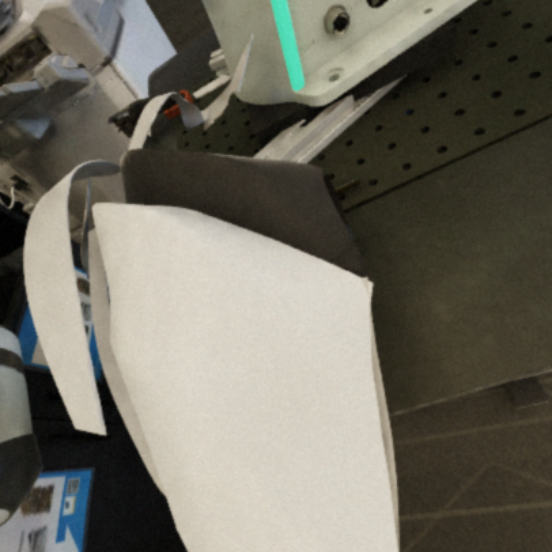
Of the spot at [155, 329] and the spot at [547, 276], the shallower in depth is the spot at [155, 329].
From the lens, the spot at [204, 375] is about 8 cm away.
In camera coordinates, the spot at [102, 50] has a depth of 76 cm.
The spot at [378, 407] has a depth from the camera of 8 cm.
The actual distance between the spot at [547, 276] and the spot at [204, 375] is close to 20 cm.
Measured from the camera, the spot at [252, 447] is 7 cm away.
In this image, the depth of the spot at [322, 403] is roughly 8 cm.
